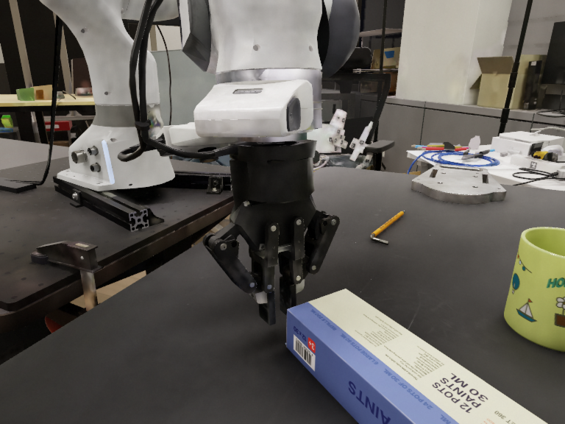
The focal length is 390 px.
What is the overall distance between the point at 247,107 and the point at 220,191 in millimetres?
539

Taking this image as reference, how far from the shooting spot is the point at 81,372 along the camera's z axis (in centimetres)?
34.4

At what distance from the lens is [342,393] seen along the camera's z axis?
12.09 inches

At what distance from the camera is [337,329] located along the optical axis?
1.096 feet

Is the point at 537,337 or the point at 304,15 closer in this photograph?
the point at 304,15

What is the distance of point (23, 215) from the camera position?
2.157ft

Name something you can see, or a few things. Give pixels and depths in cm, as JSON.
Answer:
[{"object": "orange hex key", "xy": [396, 217], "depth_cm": 69.8}, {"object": "silver metal plate", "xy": [455, 186], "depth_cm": 84.2}]

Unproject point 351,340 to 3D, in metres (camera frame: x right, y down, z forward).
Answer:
(0.056, 0.104, 0.320)

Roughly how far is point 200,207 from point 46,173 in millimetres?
331

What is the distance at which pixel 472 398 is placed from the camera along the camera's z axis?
264mm

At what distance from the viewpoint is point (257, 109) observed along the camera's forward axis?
0.25 metres

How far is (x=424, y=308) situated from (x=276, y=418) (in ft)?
0.73

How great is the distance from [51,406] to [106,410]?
1.73 inches

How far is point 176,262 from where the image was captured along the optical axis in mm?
542

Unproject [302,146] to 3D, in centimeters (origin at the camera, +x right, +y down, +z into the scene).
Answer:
(1.6, -5.4, 32.2)

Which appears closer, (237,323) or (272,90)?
(272,90)

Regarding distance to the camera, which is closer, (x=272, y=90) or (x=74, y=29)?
(x=272, y=90)

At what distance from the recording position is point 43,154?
1171 mm
